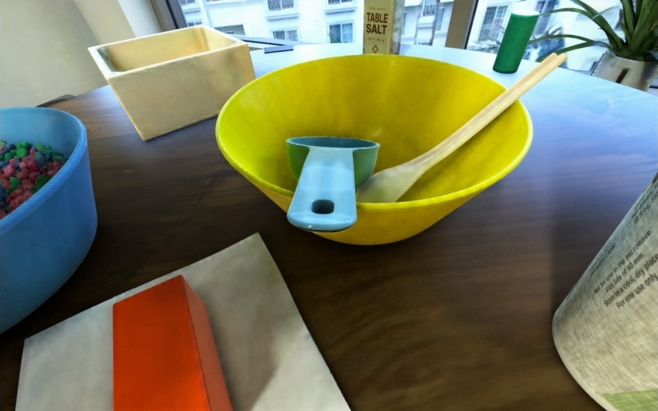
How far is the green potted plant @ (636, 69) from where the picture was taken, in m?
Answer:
0.539 meters
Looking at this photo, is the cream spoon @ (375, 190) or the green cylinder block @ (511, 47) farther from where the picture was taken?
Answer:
the green cylinder block
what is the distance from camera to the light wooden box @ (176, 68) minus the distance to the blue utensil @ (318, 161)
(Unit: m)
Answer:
0.132 meters
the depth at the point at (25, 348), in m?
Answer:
0.138 meters
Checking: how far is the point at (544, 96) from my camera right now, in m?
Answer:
0.306 meters
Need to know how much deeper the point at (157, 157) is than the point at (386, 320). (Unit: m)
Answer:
0.117 meters
